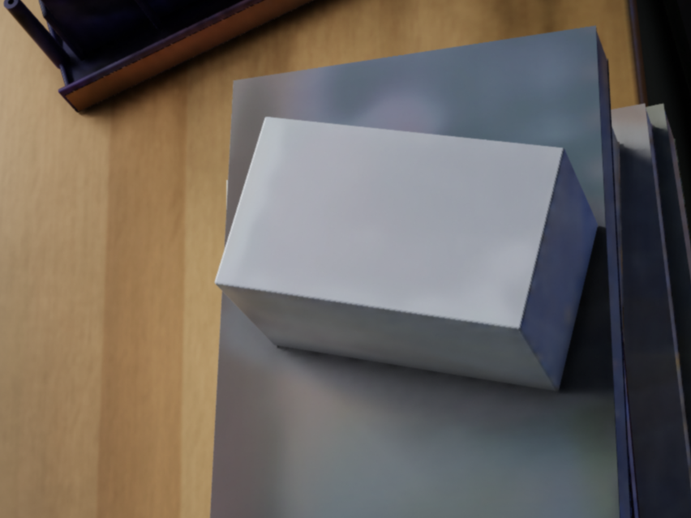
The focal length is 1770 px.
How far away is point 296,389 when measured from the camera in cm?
69.9

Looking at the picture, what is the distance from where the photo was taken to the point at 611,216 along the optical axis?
27.77 inches

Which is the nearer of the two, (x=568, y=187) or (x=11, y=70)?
(x=568, y=187)

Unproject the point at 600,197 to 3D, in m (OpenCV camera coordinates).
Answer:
(0.100, -0.024, 0.692)

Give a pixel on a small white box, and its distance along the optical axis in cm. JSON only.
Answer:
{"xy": [475, 215], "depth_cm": 63.1}

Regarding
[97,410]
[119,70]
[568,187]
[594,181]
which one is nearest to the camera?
[568,187]

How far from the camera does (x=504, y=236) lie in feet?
2.047

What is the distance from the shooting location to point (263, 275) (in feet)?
2.129

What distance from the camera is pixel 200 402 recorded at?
2.979 feet

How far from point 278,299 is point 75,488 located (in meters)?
0.301

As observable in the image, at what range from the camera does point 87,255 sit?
96.7 centimetres

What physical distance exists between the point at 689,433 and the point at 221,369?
216mm

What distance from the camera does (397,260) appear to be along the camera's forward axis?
0.634m

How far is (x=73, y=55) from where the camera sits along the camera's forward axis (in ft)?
3.354

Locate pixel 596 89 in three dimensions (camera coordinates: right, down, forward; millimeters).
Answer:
(101, -68, 712)

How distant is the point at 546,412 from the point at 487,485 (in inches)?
1.39

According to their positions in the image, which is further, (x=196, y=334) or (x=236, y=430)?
(x=196, y=334)

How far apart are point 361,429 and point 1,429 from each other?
12.55 inches
